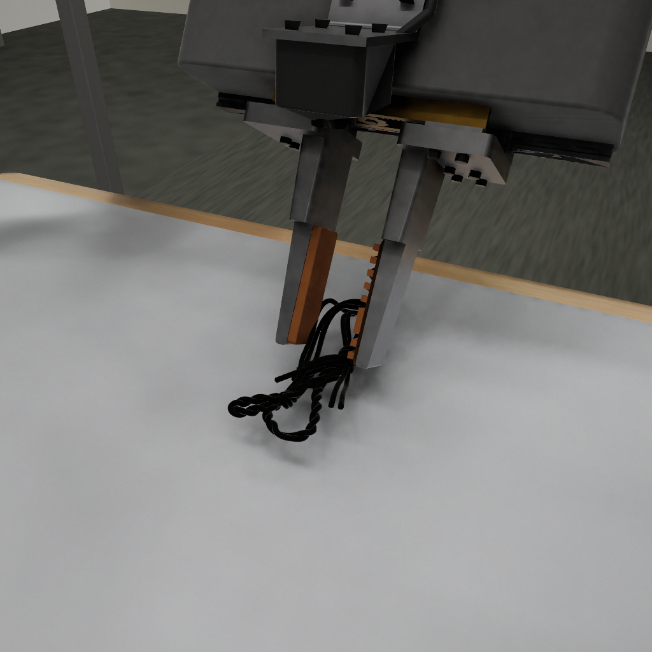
Operator: How far from the camera would you say the spot at pixel (144, 452) is in inches? Tell me briefly.
Robot: About 7.6 in.
Operator: Which of the spot at pixel (177, 379) and the spot at pixel (423, 558) is at the front, depth-wise? Tell me briefly.
Robot: The spot at pixel (423, 558) is closest.
Operator: please estimate depth for the spot at pixel (128, 601)
[inches] Tell me briefly.
Robot: Looks like 6.0 in.
